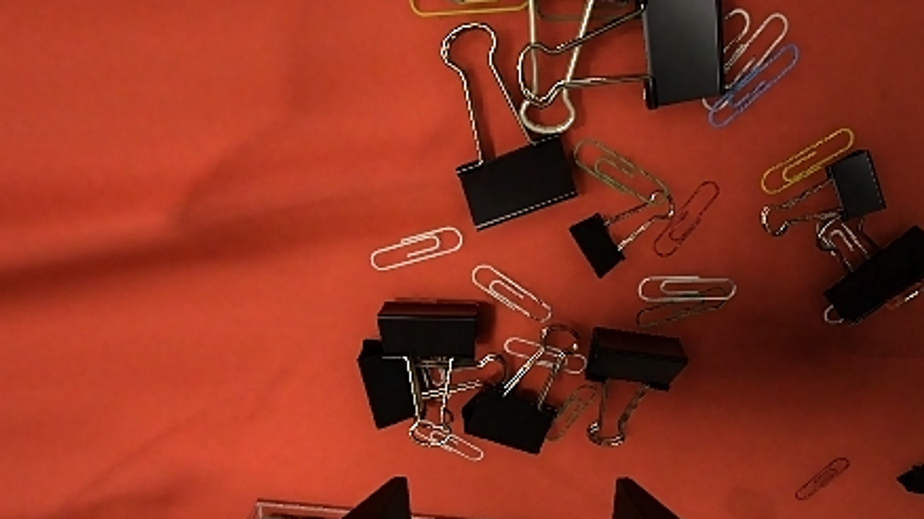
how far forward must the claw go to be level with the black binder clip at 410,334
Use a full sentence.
Projected onto the approach axis, the distance from the fingertips to the black binder clip at 410,334 comes to 2.6 in.

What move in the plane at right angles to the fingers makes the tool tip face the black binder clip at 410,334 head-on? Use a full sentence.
Aiming the tool tip at the black binder clip at 410,334 without moving forward requires 1.3 in to the left and 0.4 in up.

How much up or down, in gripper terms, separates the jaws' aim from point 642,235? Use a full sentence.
Aligning the fingers with point 642,235, as seen in the wrist camera, takes a vertical move of 1.6 in up.

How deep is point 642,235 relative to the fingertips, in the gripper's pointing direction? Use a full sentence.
Depth-wise, along the approach, point 642,235 lies in front of the fingers by 3.0 in.

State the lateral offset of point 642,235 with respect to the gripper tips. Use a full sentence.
The side-to-side move that centers the gripper on point 642,235 is 1.6 in to the right.

